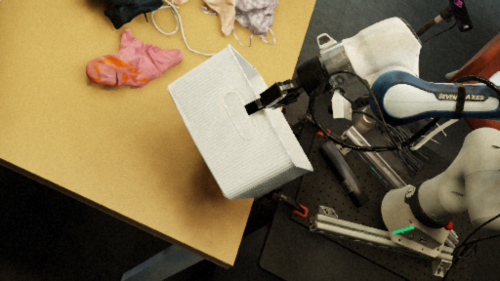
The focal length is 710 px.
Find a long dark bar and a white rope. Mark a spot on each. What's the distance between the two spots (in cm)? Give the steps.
Long dark bar: at (359, 198), depth ≈ 194.2 cm
White rope: at (169, 4), depth ≈ 190.1 cm
Offset across the image ≈ 73.9 cm
Depth offset = 194.2 − 190.1 = 4.1 cm
Distance = √(offset across the image² + depth offset²) = √(73.9² + 4.1²) = 74.0 cm
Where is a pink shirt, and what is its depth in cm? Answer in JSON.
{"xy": [124, 68], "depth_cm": 173.6}
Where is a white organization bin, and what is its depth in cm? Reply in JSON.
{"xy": [214, 114], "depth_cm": 144.0}
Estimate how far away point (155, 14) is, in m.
1.891
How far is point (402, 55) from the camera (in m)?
1.330
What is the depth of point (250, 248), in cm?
261.8
